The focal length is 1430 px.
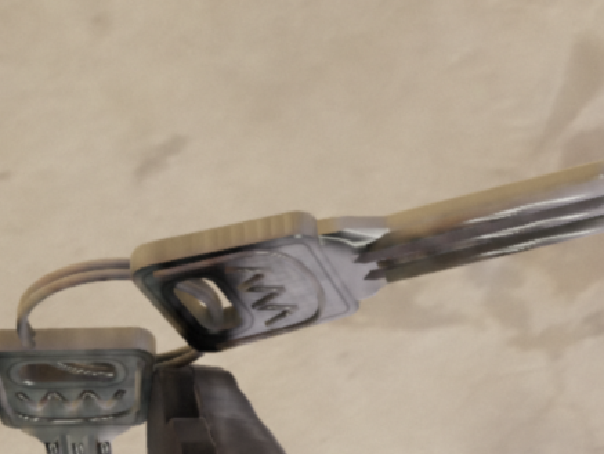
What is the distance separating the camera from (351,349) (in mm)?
286

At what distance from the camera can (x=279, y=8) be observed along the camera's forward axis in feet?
0.753

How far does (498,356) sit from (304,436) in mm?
44

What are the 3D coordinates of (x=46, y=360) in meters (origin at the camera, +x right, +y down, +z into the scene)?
(-0.025, 0.013, 0.139)

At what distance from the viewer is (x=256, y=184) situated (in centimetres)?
25.0

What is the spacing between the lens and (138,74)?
0.227 metres

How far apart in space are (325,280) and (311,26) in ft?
0.360

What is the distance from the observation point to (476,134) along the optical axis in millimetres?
262

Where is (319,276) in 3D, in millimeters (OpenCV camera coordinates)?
(2, 4, 130)

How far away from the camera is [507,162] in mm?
270

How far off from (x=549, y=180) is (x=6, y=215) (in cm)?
13.0

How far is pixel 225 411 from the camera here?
0.424 feet

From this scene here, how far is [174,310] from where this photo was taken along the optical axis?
0.133 meters

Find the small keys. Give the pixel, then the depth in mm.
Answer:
(38, 378), 143 mm

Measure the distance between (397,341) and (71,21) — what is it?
0.106 meters
